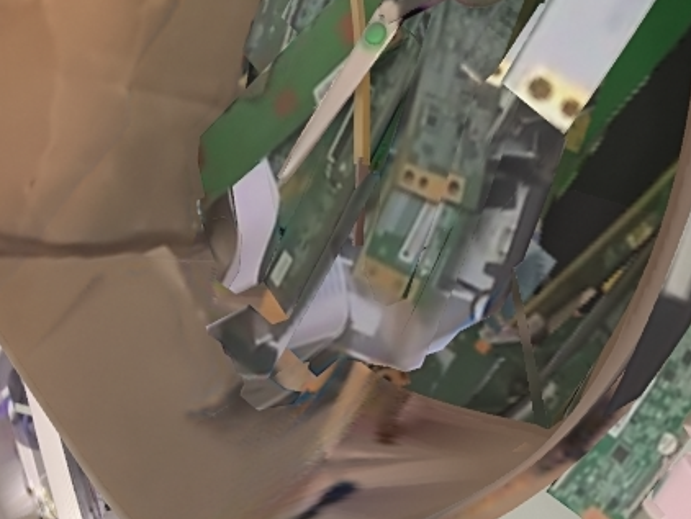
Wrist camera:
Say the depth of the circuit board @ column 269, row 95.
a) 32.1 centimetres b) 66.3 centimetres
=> a
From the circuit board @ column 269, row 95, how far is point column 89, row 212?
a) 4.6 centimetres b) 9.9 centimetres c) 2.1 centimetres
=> b
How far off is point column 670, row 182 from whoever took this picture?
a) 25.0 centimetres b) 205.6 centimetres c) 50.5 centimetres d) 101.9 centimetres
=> a
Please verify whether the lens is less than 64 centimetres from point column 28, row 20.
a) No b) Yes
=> b
